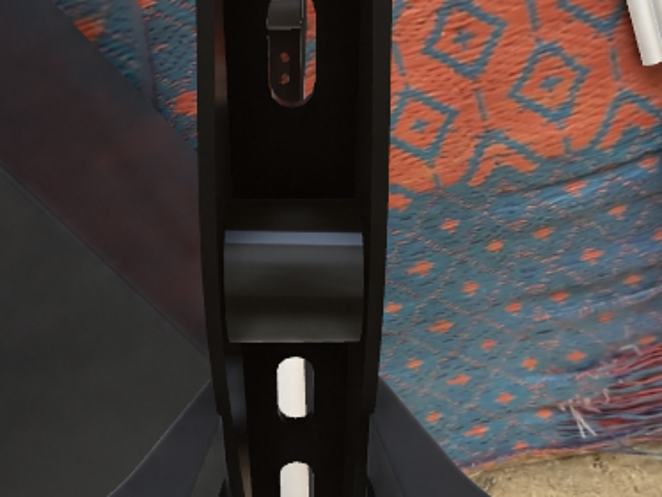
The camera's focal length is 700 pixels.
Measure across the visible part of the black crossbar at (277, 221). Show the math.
True span ≈ 2.0 cm
Opposite edges: (198, 221), (386, 221)
Apparent span = 386 - 198 = 188 px
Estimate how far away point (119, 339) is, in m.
0.30
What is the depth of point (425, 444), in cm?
8.0
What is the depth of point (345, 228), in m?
0.08
